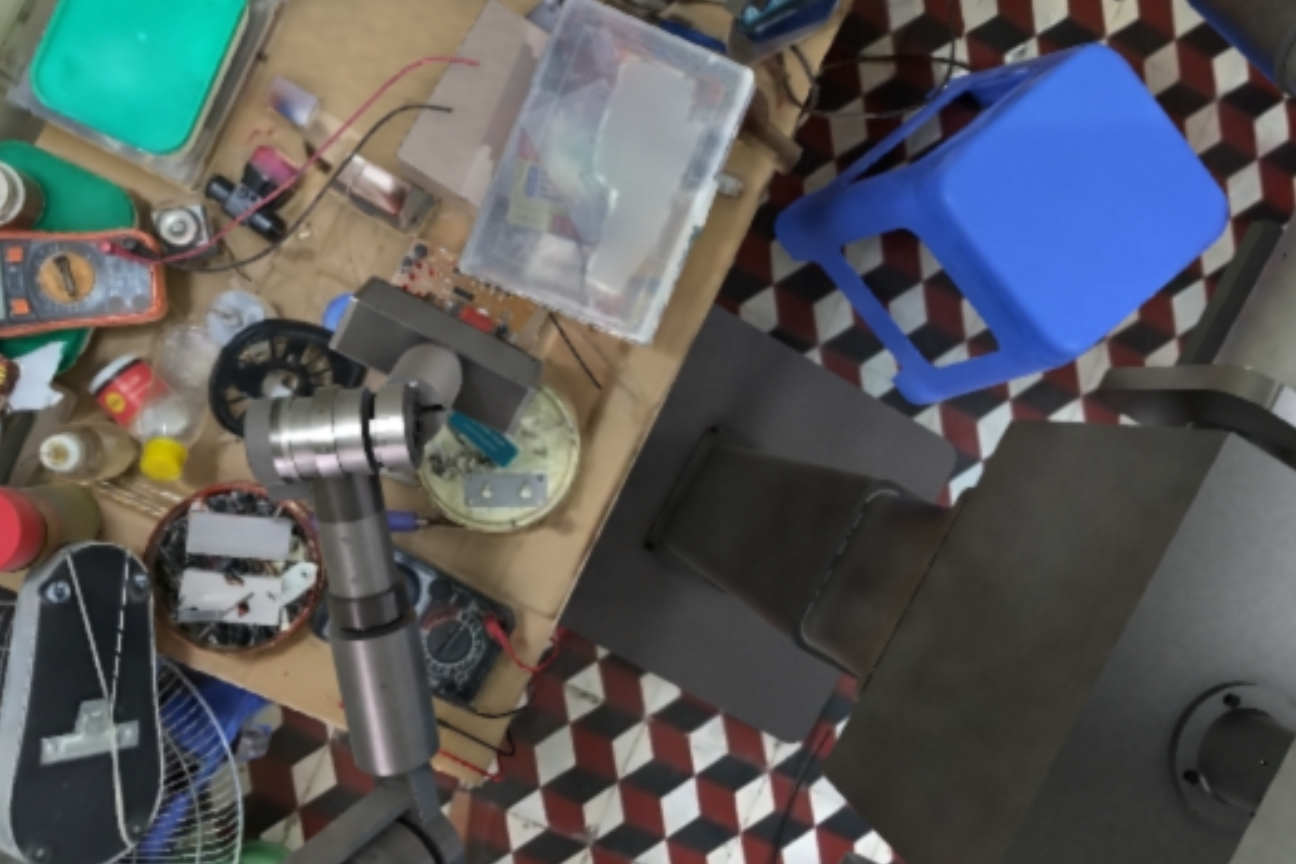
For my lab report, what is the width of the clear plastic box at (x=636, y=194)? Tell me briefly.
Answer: Around 172 millimetres, I'd say.
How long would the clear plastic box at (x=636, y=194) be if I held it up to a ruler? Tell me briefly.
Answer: Probably 243 millimetres.
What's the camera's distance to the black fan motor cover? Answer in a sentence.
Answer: Its depth is about 1070 millimetres.
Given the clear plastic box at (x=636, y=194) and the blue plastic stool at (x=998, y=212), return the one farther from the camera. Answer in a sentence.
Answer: It would be the blue plastic stool.
